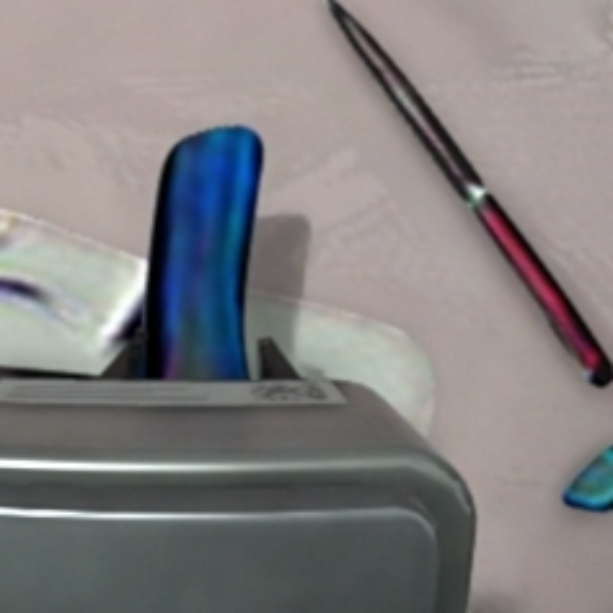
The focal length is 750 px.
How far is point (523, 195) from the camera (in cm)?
29.9
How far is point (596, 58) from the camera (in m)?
0.316
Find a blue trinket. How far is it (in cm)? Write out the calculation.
Location: (205, 172)
Opposite edges: (147, 249), (250, 255)
Apparent size = √((250 - 147)² + (255 - 249)²) = 103 px
Actual size ≈ 2.7 cm
Distance = focal length × actual size / apparent size = 750 × 2.7 / 103 = 19.7 cm
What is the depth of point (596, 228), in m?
0.300
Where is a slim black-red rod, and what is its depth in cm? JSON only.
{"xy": [508, 234], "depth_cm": 28.7}
